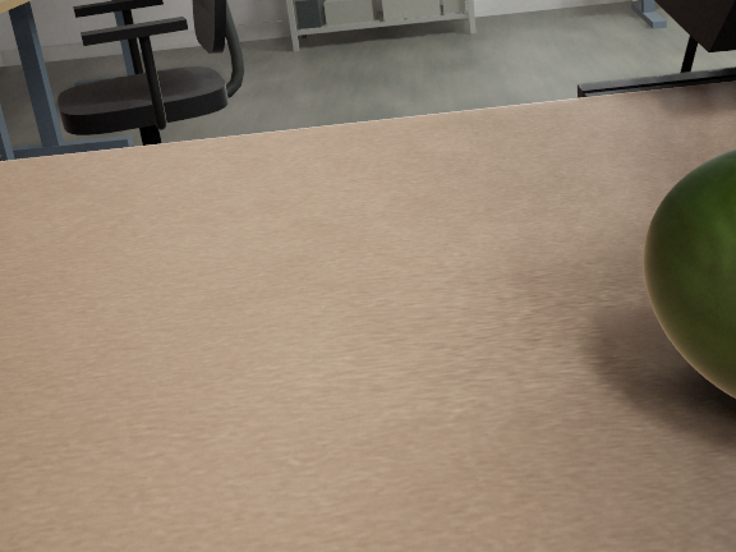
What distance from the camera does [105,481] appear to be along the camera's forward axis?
0.232m

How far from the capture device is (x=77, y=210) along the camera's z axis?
0.419m

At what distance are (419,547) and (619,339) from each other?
0.302ft

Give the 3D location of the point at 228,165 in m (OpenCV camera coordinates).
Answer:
(-0.060, -0.047, 0.453)

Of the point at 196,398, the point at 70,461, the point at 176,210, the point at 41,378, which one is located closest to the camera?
the point at 70,461

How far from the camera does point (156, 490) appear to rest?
0.226 m

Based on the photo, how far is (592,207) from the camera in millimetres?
352

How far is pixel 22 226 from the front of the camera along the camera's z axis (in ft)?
1.339

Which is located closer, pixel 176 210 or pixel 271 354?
pixel 271 354

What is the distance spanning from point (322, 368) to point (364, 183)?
151 mm

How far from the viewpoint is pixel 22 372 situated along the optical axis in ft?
0.946

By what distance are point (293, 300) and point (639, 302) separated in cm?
10.0

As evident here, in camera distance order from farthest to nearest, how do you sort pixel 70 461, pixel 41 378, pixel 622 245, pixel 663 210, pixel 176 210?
1. pixel 176 210
2. pixel 622 245
3. pixel 41 378
4. pixel 70 461
5. pixel 663 210

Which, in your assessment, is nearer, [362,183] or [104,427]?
[104,427]

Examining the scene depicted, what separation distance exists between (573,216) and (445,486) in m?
0.156

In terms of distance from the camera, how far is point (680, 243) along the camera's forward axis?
20.9 cm

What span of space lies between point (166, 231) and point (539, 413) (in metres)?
0.190

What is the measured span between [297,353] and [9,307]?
0.109 meters

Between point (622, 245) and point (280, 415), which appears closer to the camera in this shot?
point (280, 415)

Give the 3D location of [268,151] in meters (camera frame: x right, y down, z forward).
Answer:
(-0.044, -0.055, 0.466)

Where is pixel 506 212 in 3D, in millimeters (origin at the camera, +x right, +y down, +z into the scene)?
(47, -22, 358)

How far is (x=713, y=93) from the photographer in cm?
46.7

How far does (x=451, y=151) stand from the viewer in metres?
0.433
